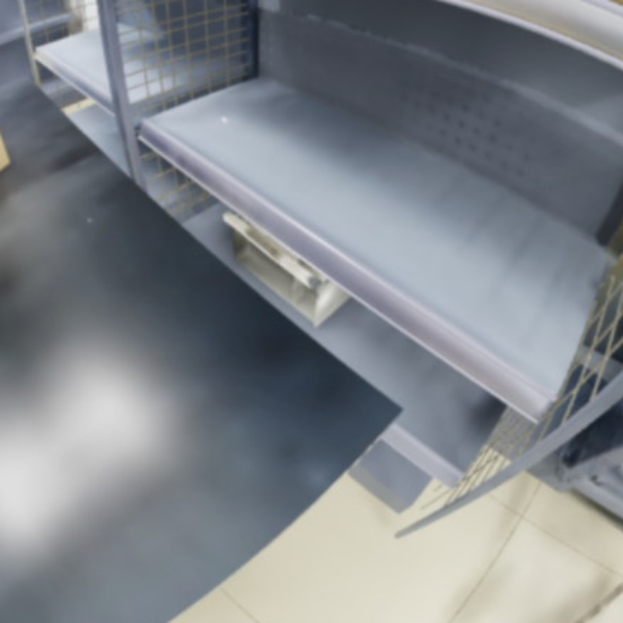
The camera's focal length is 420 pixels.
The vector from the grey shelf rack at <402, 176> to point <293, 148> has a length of 16 cm.
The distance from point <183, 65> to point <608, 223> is 86 cm.
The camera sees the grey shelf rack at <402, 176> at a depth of 53 cm.
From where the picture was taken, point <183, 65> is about 77 cm away.
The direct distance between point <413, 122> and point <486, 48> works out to 17 cm.
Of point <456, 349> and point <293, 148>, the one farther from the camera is point <293, 148>.
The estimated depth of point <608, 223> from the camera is 44 cm.
